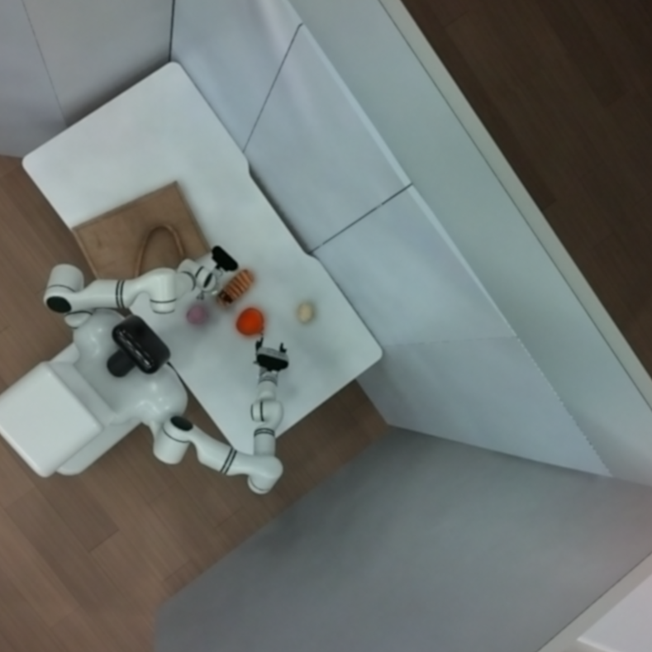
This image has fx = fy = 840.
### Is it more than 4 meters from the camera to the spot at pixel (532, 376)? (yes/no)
No

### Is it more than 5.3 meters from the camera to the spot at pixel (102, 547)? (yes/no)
No

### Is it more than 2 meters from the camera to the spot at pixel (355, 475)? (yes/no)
Yes

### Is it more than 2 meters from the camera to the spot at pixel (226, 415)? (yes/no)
Yes

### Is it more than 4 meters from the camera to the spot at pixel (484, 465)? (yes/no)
No

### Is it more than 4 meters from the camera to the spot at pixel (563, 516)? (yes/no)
No

